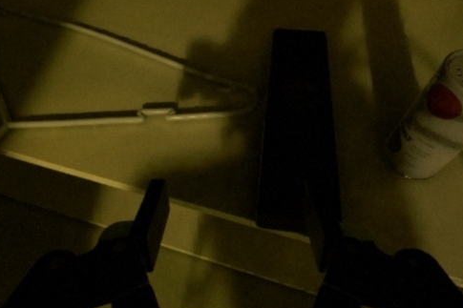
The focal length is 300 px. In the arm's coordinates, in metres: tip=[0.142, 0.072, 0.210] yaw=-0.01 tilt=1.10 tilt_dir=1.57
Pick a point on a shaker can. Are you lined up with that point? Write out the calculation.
Shaker can: at (439, 122)
Where the gripper would land if lowered straight down: (237, 273)
Error right in the picture ≈ 0.120 m
Error up in the picture ≈ 0.036 m
Picture right, in the arm's axes = (cos(yaw), sin(yaw)) = (cos(-0.01), sin(-0.01)) = (1.000, -0.010)
Picture up, in the arm's axes = (-sin(yaw), cos(yaw)) = (0.010, 1.000)
Move = error right · picture right + error up · picture up = 0.120 · (1.000, -0.010) + 0.036 · (0.010, 1.000) = (0.120, 0.035) m
New position = tip + move = (0.142, 0.072) + (0.120, 0.035) = (0.262, 0.107) m
Length of the move = √(0.120² + 0.035²) = 0.125 m
Lined up (within 0.02 m)? 0.125 ≥ 0.02, so no
